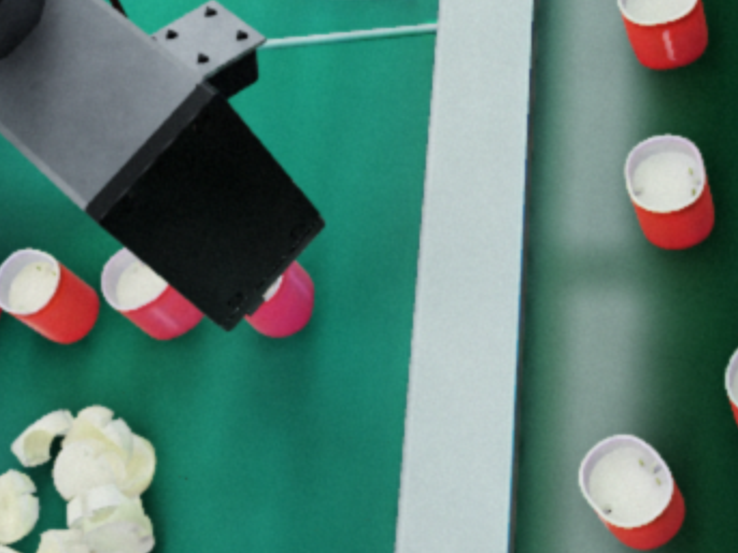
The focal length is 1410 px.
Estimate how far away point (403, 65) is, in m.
0.60
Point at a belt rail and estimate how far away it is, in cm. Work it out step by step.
Position in the image: (467, 291)
Opposite edges: (428, 136), (533, 144)
Apparent size = √((533 - 428)² + (144 - 136)²) = 105 px
Physical size ≈ 4.3 cm
Distance = focal length · physical size / apparent size = 1410 · 4.3 / 105 = 57.7 cm
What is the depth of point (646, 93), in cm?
56.0
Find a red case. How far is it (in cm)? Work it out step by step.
Position in the image: (678, 203)
Opposite edges: (656, 136), (682, 249)
Apparent size = √((682 - 656)² + (249 - 136)²) = 116 px
Physical size ≈ 4.4 cm
Distance = focal length · physical size / apparent size = 1410 · 4.4 / 116 = 53.5 cm
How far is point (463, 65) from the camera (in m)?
0.58
